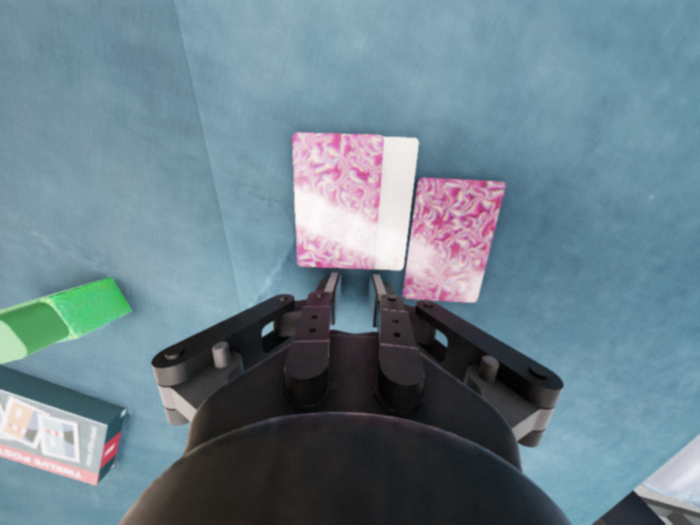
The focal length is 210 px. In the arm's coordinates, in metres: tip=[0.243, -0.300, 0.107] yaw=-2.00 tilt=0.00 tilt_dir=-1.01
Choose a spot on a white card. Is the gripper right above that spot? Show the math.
White card: at (401, 185)
Where the gripper would land: (354, 285)
Offset right in the picture ≈ 0.027 m
Offset up in the picture ≈ 0.073 m
Picture right, in the arm's axes = (cos(yaw), sin(yaw)) = (cos(-2.00), sin(-2.00)) = (-0.416, -0.909)
Picture up, in the arm's axes = (-sin(yaw), cos(yaw)) = (0.909, -0.416)
Move = offset right * picture right + offset up * picture up = 0.027 * (-0.416, -0.909) + 0.073 * (0.909, -0.416) = (0.055, -0.055) m
Target = tip + move = (0.243, -0.300) + (0.055, -0.055) = (0.298, -0.355) m
Length of the move = sqrt(0.055^2 + (-0.055)^2) = 0.078 m
Lined up (within 0.02 m)? 0.078 >= 0.02, so no
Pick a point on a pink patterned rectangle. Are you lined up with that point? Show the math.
Pink patterned rectangle: at (456, 205)
Where the gripper would land: (354, 285)
Offset right in the picture ≈ 0.064 m
Offset up in the picture ≈ 0.061 m
Picture right, in the arm's axes = (cos(yaw), sin(yaw)) = (cos(-2.00), sin(-2.00)) = (-0.416, -0.909)
Picture up, in the arm's axes = (-sin(yaw), cos(yaw)) = (0.909, -0.416)
Move = offset right * picture right + offset up * picture up = 0.064 * (-0.416, -0.909) + 0.061 * (0.909, -0.416) = (0.029, -0.084) m
Target = tip + move = (0.243, -0.300) + (0.029, -0.084) = (0.272, -0.384) m
Length of the move = sqrt(0.029^2 + (-0.084)^2) = 0.089 m
Lined up (within 0.02 m)? 0.089 >= 0.02, so no
